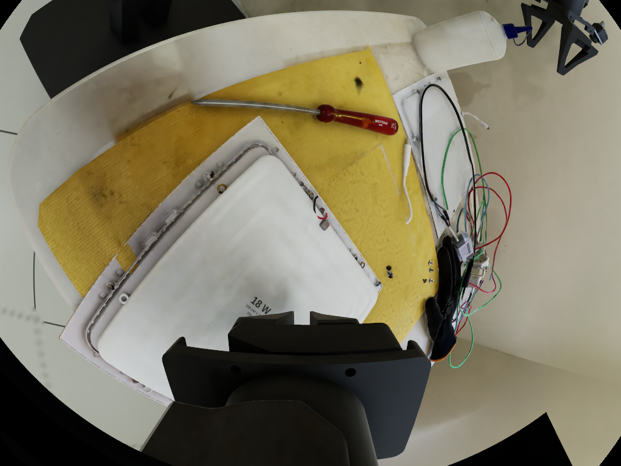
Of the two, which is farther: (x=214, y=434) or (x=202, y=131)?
(x=202, y=131)

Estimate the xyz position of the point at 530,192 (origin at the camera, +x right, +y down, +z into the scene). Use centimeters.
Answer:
(54.3, -10.1, 46.2)

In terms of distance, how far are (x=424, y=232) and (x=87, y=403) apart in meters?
1.250

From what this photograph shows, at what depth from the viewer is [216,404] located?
0.265 feet

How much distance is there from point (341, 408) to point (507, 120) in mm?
640

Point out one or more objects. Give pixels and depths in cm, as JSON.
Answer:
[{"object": "white plastic bottle", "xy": [436, 47], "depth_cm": 27.2}, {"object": "black cable", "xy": [467, 274], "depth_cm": 39.4}, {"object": "red handled screwdriver", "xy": [376, 121], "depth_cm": 22.7}, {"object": "black work glove", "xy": [450, 263], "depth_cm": 36.2}]

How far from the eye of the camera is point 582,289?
421 millimetres

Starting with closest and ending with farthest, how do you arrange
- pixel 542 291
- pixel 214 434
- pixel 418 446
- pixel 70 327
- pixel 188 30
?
1. pixel 214 434
2. pixel 70 327
3. pixel 188 30
4. pixel 542 291
5. pixel 418 446

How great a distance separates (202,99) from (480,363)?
122.7cm

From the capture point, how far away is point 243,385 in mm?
78

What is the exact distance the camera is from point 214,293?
161 millimetres

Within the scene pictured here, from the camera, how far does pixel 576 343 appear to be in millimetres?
479

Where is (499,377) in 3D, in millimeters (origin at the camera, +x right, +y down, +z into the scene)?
(765, 586, 718)

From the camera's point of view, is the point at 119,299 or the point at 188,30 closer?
the point at 119,299

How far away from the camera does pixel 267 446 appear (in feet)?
0.134

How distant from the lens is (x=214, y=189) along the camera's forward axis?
0.161 meters

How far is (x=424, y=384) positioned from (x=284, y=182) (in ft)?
0.513

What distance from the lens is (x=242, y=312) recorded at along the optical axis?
17.3cm
